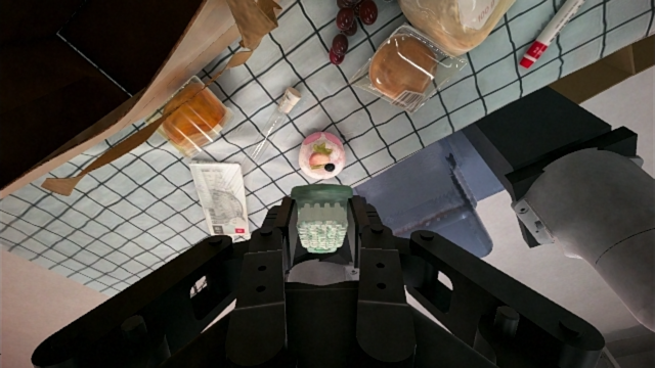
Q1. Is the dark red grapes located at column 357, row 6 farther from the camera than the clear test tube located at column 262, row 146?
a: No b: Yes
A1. a

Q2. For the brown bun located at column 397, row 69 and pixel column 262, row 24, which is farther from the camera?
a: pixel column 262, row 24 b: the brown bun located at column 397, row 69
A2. b

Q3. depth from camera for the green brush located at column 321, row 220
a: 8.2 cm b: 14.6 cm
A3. b

